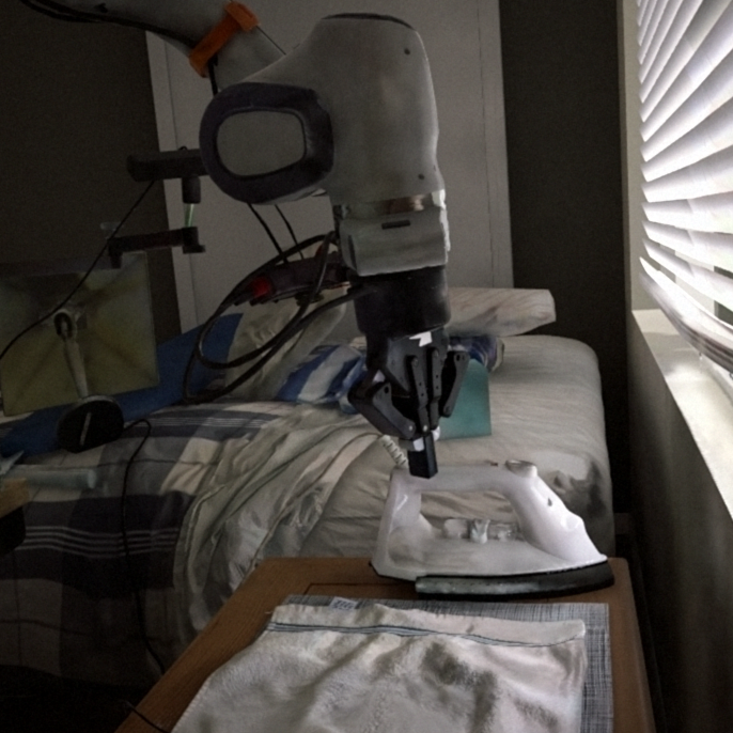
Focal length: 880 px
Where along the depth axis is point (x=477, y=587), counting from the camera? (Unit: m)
approximately 0.87 m
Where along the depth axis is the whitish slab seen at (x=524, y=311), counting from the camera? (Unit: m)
approximately 1.77 m
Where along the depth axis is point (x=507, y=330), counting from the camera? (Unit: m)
approximately 1.79 m
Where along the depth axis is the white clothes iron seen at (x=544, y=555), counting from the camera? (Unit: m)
approximately 0.88 m
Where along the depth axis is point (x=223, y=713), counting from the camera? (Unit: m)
approximately 0.70 m
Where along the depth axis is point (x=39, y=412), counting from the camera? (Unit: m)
approximately 1.68 m
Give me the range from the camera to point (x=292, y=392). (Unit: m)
approximately 1.72 m
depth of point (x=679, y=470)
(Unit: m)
approximately 1.19 m
